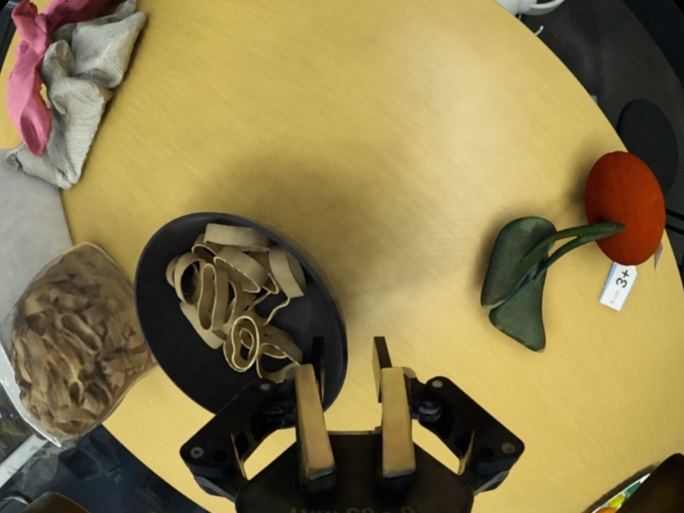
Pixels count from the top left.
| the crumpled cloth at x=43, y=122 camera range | 6.2 in |
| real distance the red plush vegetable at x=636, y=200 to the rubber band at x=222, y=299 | 11.5 in |
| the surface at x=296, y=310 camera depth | 9.3 in |
